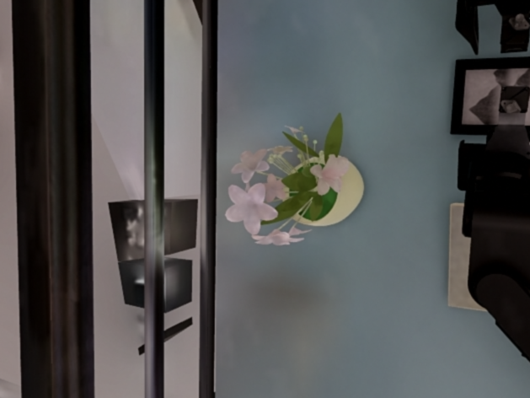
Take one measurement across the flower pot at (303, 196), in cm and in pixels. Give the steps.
Actual size ≈ 18.1 cm
Edges: (234, 202), (352, 164)
Size in the image = sqrt((352 - 234)^2 + (202 - 164)^2) = 124 px
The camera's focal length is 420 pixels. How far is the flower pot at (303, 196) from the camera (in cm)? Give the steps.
Distance = focal length * actual size / size in the image = 420 * 18.1 / 124 = 61.3 cm
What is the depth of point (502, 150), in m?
0.451
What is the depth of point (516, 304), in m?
0.392
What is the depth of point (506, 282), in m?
0.390
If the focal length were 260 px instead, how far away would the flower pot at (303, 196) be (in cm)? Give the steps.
Distance = focal length * actual size / size in the image = 260 * 18.1 / 124 = 38.0 cm
